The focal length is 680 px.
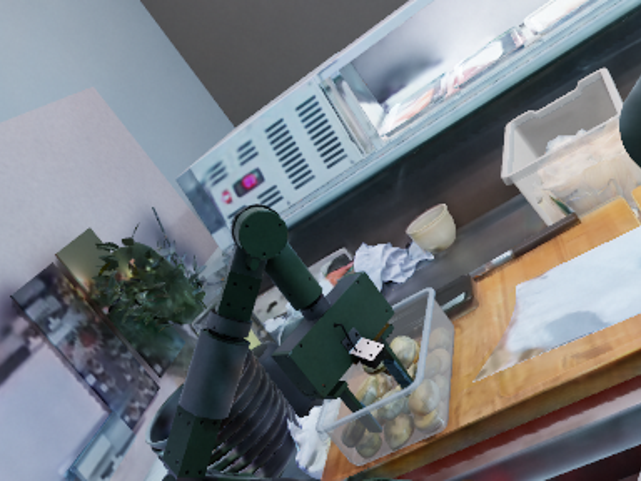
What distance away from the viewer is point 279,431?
1004 millimetres

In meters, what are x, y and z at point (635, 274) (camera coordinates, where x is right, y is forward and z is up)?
(0.380, 0.838, -0.041)

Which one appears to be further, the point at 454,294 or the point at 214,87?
the point at 214,87

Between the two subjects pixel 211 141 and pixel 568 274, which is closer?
pixel 568 274

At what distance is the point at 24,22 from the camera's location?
6.016 feet

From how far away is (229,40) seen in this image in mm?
2542

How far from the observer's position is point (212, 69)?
2.597 metres

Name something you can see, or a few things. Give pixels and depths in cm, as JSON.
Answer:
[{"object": "leafy plant", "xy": [141, 284], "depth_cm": 142.7}, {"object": "small beige cup", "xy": [441, 234], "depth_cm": 140.1}, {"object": "wooden cutting board", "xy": [556, 379], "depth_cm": 76.4}, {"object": "knife", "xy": [506, 258], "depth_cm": 108.6}]

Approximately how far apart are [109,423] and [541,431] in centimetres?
87.4

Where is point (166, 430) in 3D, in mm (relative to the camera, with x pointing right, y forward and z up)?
(-246, 1081, -302)

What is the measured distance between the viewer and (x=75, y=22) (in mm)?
2065

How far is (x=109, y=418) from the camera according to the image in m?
1.335

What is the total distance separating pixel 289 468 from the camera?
1064 mm

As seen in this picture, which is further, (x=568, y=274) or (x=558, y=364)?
(x=568, y=274)

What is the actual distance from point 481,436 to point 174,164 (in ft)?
5.058

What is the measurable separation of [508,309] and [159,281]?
2.479 ft

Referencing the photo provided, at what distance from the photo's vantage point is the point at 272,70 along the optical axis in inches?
100.67

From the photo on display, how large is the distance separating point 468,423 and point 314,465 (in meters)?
0.298
